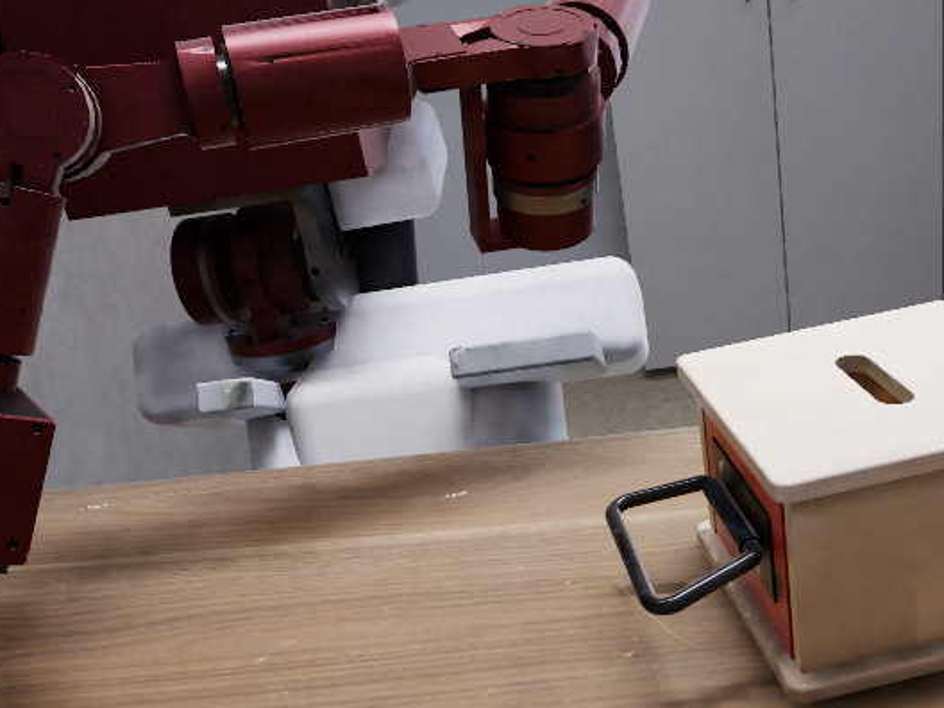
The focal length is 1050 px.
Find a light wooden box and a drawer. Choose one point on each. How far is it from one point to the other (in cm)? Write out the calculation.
Light wooden box: at (868, 490), depth ≈ 43.1 cm
Drawer: at (728, 483), depth ≈ 51.7 cm
Gap across the image ≈ 4.2 cm
Depth gap = 51.7 - 43.1 = 8.6 cm
Straight-line distance = √(gap across the image² + depth gap²) = √(4.2² + 8.6²) = 9.6 cm
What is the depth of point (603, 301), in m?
1.00
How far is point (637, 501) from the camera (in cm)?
54.2
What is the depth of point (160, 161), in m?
0.92
